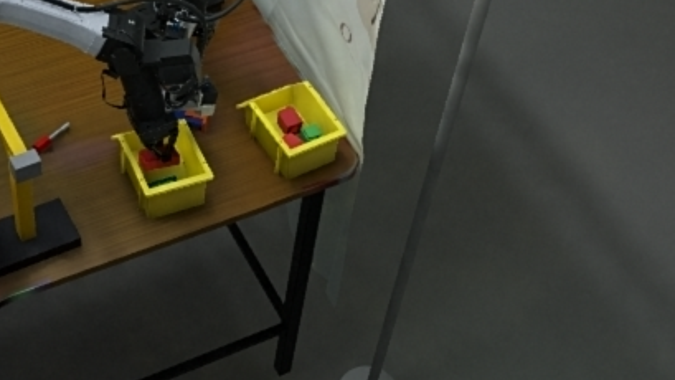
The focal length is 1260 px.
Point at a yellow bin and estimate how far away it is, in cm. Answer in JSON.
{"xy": [258, 114], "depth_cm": 215.4}
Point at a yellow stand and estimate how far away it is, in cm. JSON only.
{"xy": [50, 230], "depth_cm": 201.4}
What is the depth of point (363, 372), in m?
2.773
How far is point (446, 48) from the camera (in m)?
3.485
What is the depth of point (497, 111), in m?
3.353
